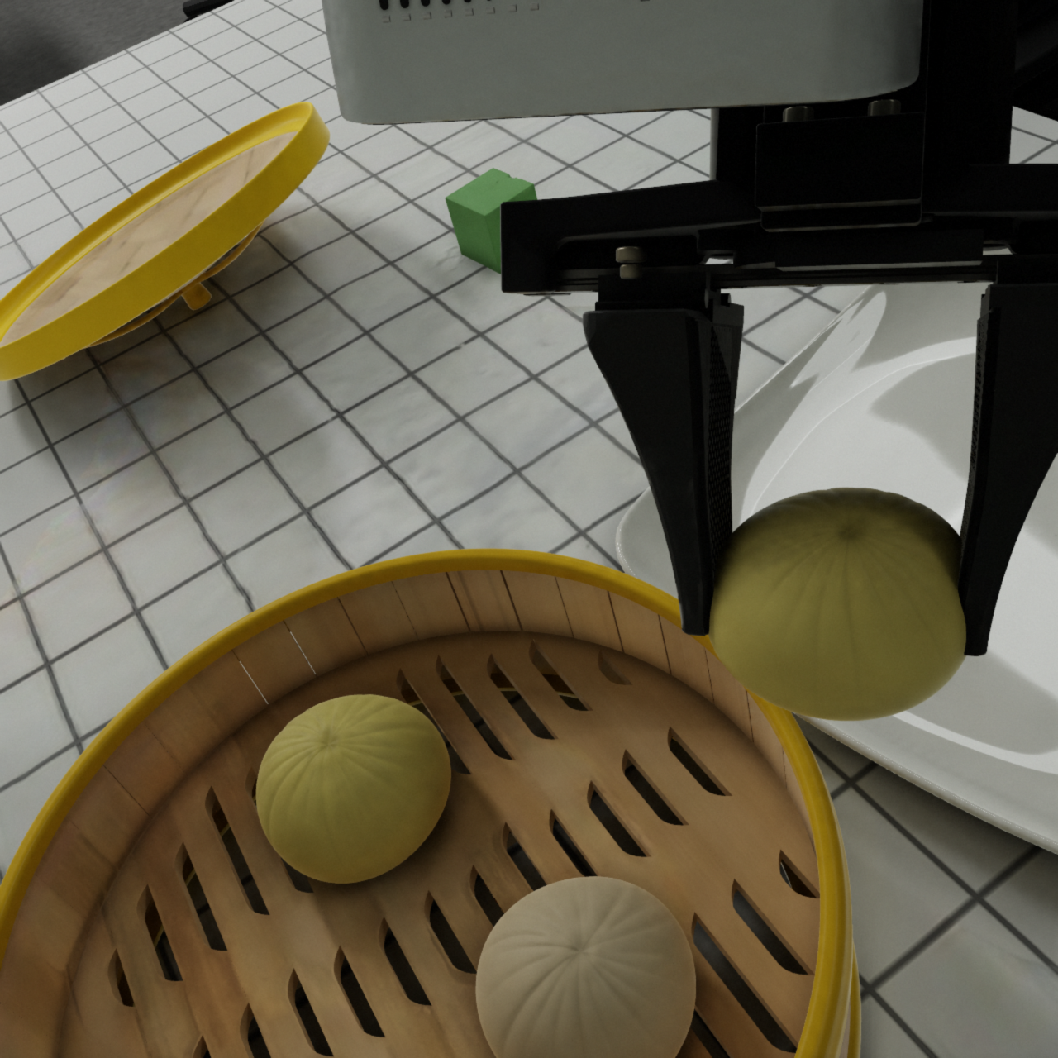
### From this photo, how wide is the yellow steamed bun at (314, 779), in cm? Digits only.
5.4

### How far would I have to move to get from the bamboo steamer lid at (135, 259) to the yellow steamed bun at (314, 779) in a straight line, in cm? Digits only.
44.8

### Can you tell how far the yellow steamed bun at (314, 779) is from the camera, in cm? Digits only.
29.9

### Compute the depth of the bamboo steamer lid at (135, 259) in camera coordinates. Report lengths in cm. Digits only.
64.8

